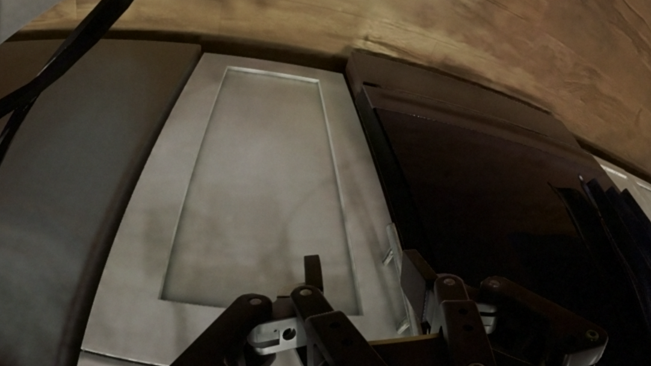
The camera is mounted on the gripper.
- Is the gripper going to be short of the spot at (30, 227) even after moving 100 millimetres in the direction it points?
- no
- For alignment with the dark towel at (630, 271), what lateral step should the arm take? [mm]
- 376 millimetres to the right
- fingertips to the dark towel, forward component along the tool axis only? [mm]
- 71 millimetres
- What is the two-direction offset between the gripper axis and the spot at (593, 270)? [mm]
- 395 millimetres to the right, 106 millimetres down
- Is the gripper going to be short of the spot at (159, 232) even after moving 300 millimetres in the direction it points?
- no
- Please report the left/right offset of the spot at (159, 232) from the gripper. [mm]
- 165 millimetres to the left
- Is the spot at (30, 227) positioned to the left or right of the gripper in this frame?
- left
- Say the depth of the spot at (593, 270). [mm]
- 338 millimetres
